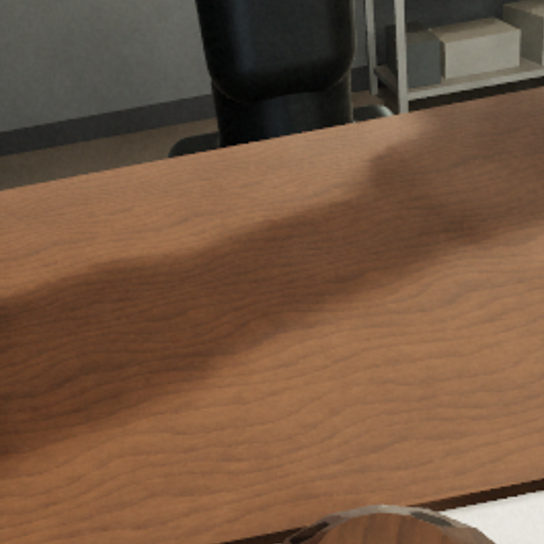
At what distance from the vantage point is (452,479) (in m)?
0.171

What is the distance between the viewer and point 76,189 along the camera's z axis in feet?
1.252

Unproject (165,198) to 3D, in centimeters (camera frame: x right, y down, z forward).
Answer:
(-5.2, -3.5, 35.4)

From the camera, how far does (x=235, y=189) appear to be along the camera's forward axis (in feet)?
1.149

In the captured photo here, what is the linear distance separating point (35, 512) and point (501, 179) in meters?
0.231

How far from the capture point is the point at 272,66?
590 mm

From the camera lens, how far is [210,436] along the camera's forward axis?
196 millimetres

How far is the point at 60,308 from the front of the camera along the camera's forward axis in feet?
0.887

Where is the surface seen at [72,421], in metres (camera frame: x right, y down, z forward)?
(-0.058, 0.044, 0.209)

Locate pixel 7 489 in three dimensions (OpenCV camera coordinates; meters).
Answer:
(-0.070, 0.057, 0.187)

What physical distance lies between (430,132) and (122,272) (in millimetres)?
181

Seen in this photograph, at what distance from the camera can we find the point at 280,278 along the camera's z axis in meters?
0.268

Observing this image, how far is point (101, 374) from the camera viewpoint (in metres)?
0.229

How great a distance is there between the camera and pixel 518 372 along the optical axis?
20.3cm
